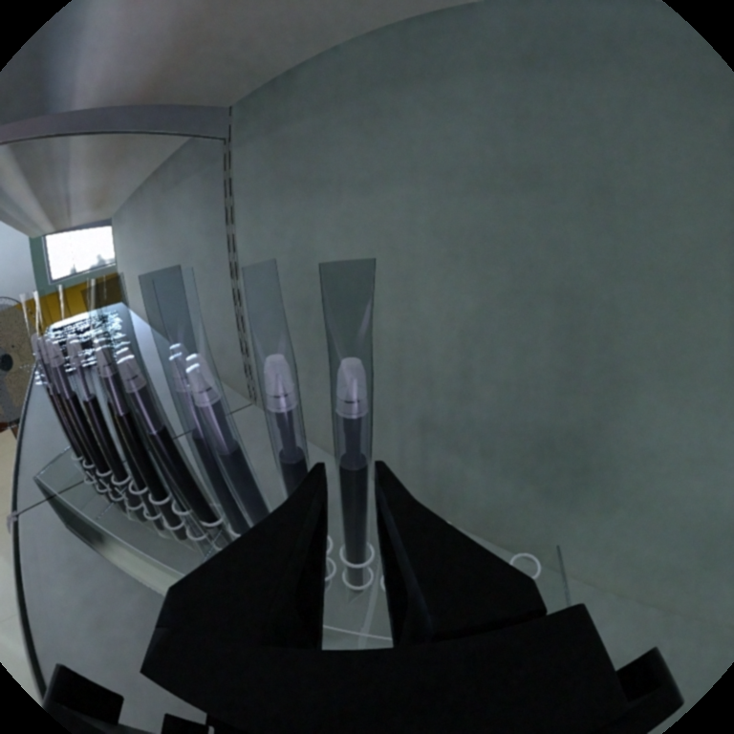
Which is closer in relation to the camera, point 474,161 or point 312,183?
point 474,161

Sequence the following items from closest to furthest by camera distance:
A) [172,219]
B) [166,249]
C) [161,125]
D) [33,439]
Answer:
[161,125] → [33,439] → [172,219] → [166,249]

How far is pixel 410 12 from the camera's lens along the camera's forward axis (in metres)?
0.09

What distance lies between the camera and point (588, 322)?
10.4 centimetres

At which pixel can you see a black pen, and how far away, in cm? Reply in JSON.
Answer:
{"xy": [275, 393], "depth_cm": 8.3}

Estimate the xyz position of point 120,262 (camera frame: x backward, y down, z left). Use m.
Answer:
(-0.716, -0.303, 0.712)

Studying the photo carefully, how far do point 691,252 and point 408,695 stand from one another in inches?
5.56

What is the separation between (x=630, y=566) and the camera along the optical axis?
11.1cm

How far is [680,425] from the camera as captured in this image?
86mm

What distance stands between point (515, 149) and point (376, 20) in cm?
10.0

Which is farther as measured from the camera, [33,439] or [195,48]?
[33,439]

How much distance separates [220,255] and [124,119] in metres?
0.16

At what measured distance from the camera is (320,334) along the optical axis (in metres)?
0.21

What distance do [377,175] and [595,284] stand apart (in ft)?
0.36

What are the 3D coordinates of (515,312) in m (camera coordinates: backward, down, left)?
(-0.124, -0.023, -0.062)

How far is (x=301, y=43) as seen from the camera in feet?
0.37

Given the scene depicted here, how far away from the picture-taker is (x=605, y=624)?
4.06 inches

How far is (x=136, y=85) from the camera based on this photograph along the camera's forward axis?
0.11 metres
